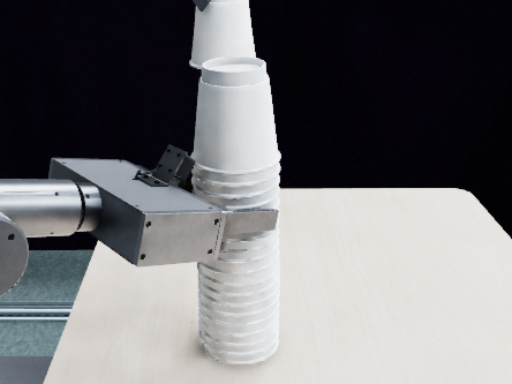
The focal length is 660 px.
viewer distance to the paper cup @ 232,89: 591 mm
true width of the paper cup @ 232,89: 72 mm
